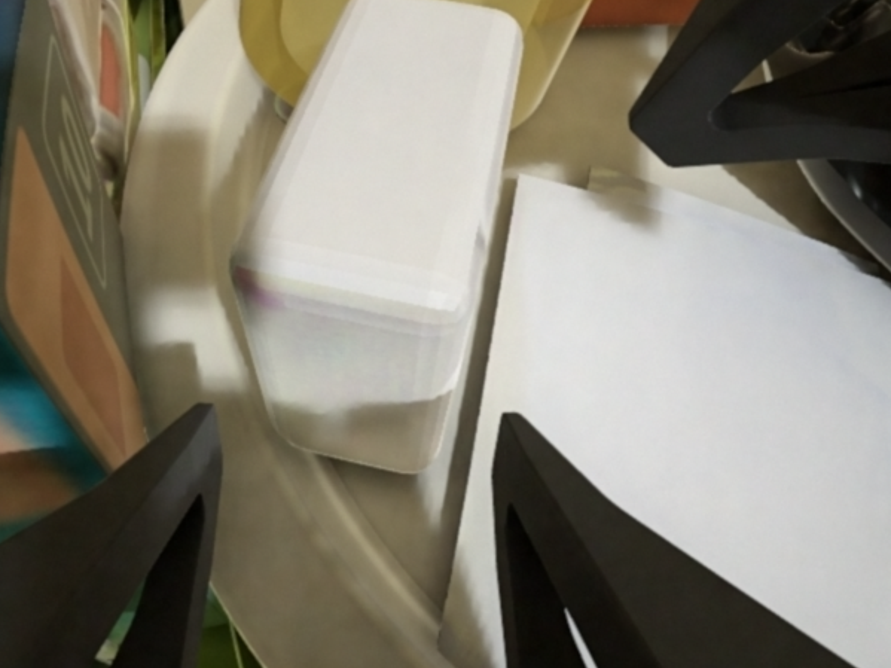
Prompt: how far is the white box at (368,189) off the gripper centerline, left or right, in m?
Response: Right: 0.002 metres.

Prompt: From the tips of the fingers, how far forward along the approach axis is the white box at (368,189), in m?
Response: Approx. 0.018 metres.

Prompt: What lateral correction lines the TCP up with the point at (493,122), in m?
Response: Right: 0.023 metres.

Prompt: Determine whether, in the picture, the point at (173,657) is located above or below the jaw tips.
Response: Below.

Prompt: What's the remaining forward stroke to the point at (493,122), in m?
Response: Approx. 0.034 metres.

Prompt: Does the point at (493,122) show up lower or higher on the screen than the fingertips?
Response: Higher.

